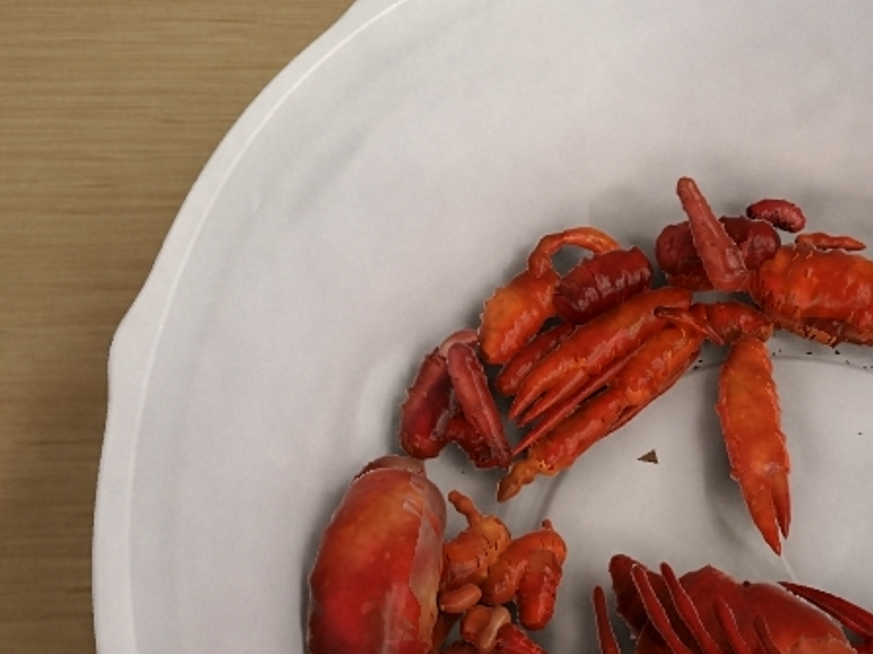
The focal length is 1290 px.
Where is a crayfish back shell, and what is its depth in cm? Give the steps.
Pixel: (380, 570)
Endpoints: (313, 565), (526, 636)
Span in pixels = √((526 − 313)² + (636 − 565)²) = 225 px
Actual span ≈ 4.1 cm
Depth = focal length × actual span ÷ span in pixels = 1290 × 4.1 ÷ 225 = 23.5 cm
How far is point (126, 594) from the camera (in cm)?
16.5
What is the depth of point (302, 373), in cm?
24.5
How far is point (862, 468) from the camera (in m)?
0.280
